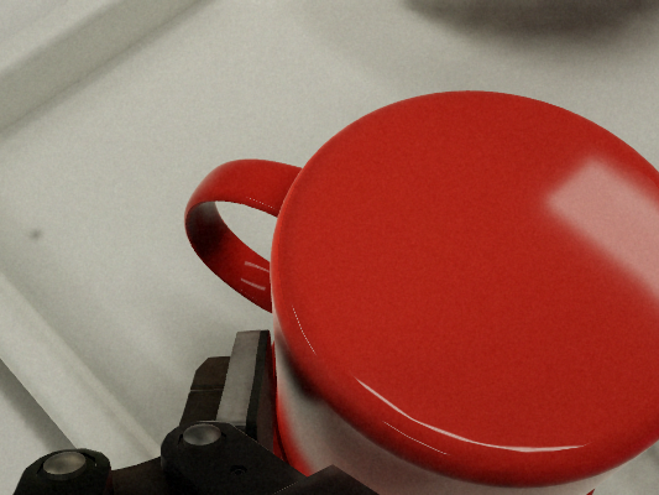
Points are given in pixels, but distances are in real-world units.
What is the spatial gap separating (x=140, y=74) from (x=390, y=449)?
199mm

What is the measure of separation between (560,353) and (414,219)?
34 millimetres

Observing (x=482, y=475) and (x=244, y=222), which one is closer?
(x=482, y=475)

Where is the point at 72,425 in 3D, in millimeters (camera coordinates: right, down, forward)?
(-65, 45, 197)

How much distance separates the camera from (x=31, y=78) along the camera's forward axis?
0.263 m

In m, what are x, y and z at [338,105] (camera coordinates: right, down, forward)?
(0.003, -0.050, 0.277)

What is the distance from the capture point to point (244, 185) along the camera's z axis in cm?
16.2

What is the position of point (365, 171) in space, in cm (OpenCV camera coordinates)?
(0.7, -1.4, 14.9)

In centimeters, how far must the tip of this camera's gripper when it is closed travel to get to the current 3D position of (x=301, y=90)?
13.9

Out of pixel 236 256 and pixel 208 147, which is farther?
pixel 208 147

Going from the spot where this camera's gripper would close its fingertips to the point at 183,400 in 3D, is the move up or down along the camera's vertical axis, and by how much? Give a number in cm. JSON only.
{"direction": "down", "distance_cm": 2.4}

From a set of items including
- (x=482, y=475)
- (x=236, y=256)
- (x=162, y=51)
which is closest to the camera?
(x=482, y=475)

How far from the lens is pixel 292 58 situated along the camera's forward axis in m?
0.288

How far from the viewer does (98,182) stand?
26.1 cm

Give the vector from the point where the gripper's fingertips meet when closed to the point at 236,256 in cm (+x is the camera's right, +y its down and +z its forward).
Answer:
(-5.3, -1.8, 3.1)

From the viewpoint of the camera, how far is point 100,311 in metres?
0.238

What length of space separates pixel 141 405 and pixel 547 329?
131mm

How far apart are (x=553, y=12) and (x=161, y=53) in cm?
14.8

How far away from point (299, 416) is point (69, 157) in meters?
0.151

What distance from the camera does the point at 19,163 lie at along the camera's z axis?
264 millimetres

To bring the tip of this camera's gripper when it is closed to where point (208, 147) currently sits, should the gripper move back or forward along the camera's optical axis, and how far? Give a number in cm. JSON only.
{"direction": "forward", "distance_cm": 9.7}

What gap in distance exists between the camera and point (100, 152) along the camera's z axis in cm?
26.6

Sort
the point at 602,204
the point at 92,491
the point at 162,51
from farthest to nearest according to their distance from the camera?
1. the point at 162,51
2. the point at 602,204
3. the point at 92,491

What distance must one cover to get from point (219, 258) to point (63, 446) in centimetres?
7.8

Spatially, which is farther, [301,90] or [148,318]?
[301,90]

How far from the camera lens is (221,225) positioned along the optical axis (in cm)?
19.9

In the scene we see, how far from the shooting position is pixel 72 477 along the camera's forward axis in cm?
10.5
